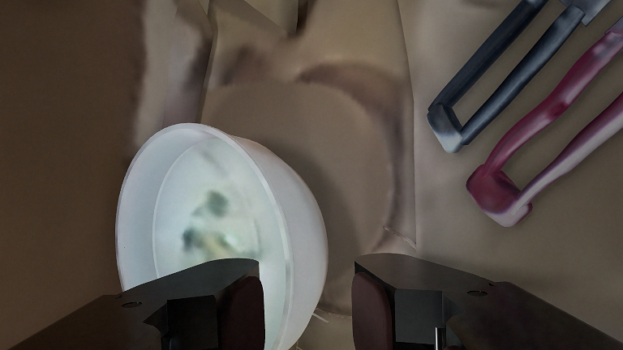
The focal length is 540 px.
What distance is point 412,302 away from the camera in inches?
5.86

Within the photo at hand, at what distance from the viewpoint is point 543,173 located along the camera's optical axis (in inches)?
7.04

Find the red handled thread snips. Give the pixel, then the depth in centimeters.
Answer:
[503,206], 18.6 centimeters

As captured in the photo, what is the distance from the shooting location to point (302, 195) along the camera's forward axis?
22.9cm

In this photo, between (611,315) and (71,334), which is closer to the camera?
(71,334)

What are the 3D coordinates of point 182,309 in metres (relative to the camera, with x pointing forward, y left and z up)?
(0.148, 0.035, -0.037)

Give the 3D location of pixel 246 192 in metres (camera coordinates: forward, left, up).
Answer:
(0.238, 0.029, -0.008)

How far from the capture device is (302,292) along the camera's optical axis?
0.217m

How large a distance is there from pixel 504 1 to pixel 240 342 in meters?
0.145

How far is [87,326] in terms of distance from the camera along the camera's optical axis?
123 millimetres

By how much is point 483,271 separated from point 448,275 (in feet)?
0.147

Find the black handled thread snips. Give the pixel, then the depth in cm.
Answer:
[585,13], 17.2 cm

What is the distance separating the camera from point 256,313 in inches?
6.89

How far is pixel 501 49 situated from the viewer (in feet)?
0.613

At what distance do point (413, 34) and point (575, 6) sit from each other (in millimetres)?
59

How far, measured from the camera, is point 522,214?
0.184 metres

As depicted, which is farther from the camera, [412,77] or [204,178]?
[204,178]

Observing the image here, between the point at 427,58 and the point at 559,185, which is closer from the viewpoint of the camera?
the point at 559,185

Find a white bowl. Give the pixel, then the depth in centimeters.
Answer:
[295,212], 21.8 centimeters

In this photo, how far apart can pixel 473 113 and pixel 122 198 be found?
179mm
